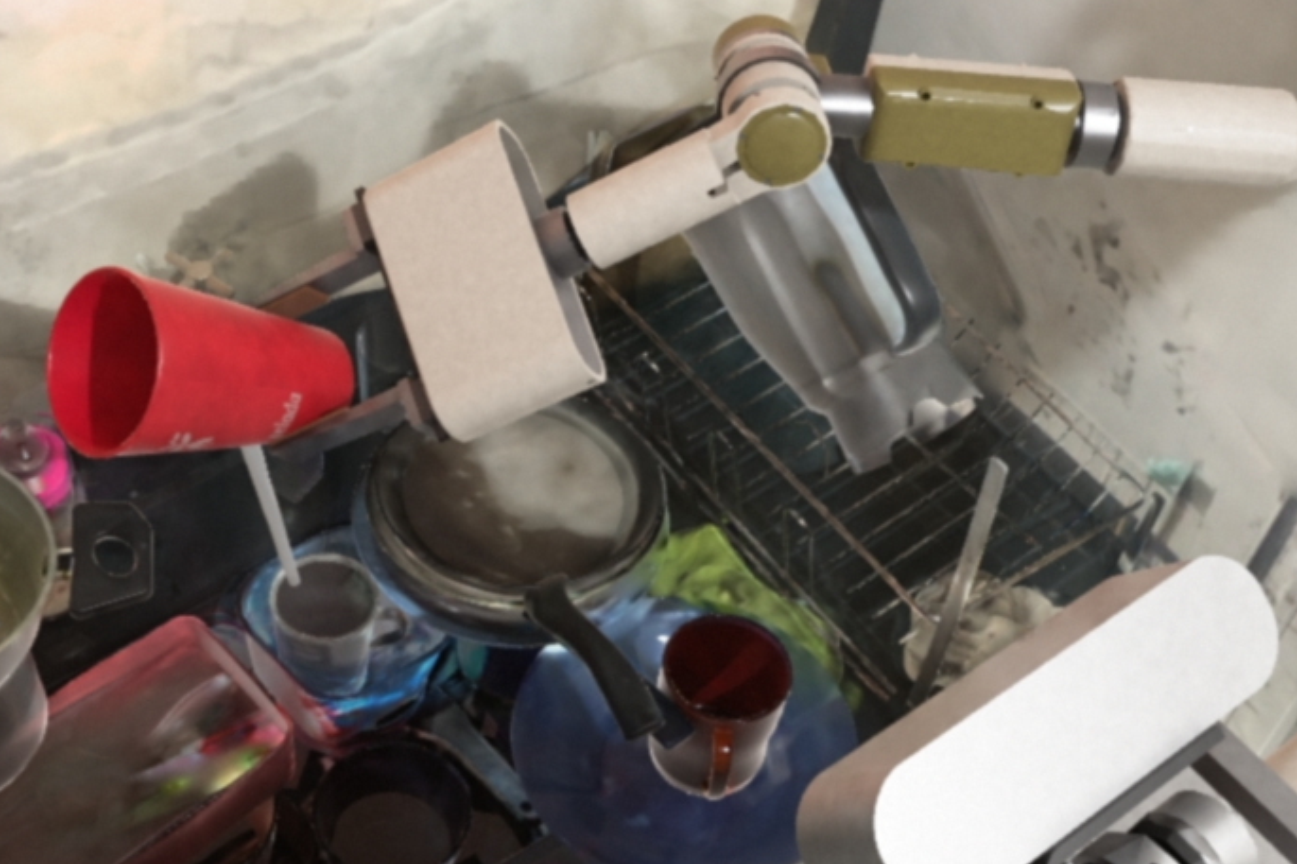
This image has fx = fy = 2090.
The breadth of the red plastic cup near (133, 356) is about 0.08 m.
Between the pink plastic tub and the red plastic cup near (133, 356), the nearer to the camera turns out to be the red plastic cup.
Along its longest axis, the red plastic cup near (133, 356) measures 0.16 m.
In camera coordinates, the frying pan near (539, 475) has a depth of 1.51 m.
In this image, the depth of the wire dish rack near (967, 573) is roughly 1.37 m.
